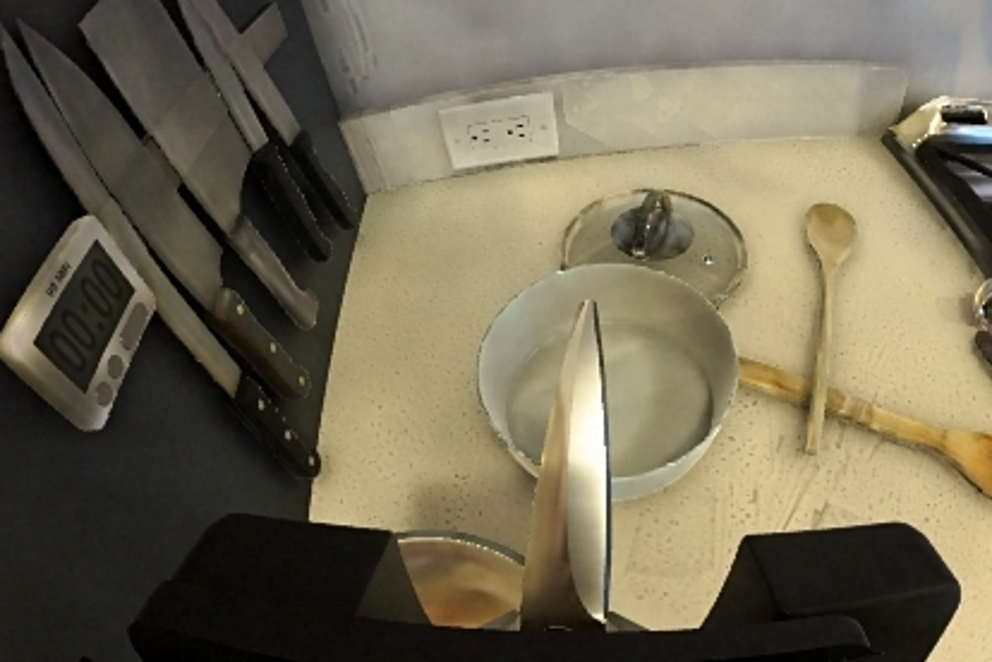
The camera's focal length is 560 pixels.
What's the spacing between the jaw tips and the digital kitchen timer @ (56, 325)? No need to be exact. 21 cm.
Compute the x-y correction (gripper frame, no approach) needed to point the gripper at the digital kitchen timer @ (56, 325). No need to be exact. 20 cm to the left; 8 cm up.
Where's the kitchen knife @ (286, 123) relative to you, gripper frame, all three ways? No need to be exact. 23 cm to the left; 15 cm up; 33 cm forward.
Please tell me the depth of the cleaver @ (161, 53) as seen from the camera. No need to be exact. 23 cm.
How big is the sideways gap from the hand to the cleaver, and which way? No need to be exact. 23 cm to the left.
